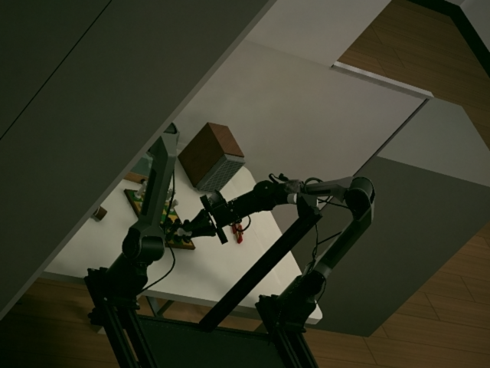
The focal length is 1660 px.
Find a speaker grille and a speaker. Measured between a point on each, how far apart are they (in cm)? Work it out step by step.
Speaker grille: at (222, 172), depth ≈ 476.5 cm
Speaker: at (193, 157), depth ≈ 481.1 cm
Gap in the image plane ≈ 9.6 cm
Depth gap = 481.1 - 476.5 = 4.6 cm
Total distance = √(gap in the image plane² + depth gap²) = √(9.6² + 4.6²) = 10.6 cm
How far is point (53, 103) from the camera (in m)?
3.829
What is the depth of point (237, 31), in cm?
340.9
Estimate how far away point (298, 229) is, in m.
4.122
